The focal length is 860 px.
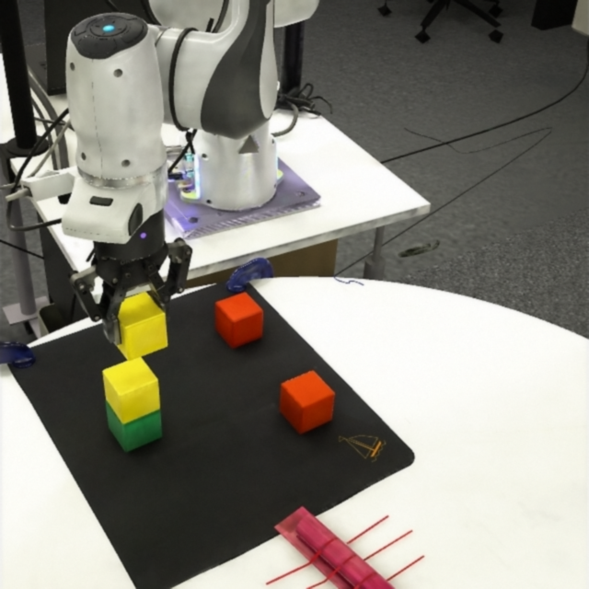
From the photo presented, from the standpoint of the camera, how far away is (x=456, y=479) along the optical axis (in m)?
1.035

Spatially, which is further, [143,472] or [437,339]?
[437,339]

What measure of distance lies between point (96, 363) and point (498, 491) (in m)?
0.546

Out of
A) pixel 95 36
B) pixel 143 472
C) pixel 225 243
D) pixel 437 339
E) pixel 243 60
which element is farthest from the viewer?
pixel 225 243

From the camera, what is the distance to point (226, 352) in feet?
3.904

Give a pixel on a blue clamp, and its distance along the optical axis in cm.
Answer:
(25, 360), 114.9 cm

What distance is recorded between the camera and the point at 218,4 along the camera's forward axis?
1.201 metres

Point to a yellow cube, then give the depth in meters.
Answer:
(145,320), 0.945 meters

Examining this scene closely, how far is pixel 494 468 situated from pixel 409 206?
0.562m

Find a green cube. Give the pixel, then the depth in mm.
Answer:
(141, 433), 1034 mm

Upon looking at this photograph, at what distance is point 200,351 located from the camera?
1.190 m

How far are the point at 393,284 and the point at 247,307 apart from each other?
0.265 m

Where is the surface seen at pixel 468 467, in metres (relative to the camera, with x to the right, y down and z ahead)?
(0.213, 0.212, 1.051)

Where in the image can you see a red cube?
(243, 322)

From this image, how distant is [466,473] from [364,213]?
54.5 cm

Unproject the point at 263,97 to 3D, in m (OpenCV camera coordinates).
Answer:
(-0.030, -0.192, 0.836)

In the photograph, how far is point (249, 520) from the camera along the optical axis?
972 mm

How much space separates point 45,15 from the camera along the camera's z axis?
1.582 m

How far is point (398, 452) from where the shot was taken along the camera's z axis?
1062mm

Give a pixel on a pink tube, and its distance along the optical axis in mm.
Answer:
[342, 571], 905 mm

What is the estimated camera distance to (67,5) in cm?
158.7

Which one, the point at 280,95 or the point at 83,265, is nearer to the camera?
the point at 83,265
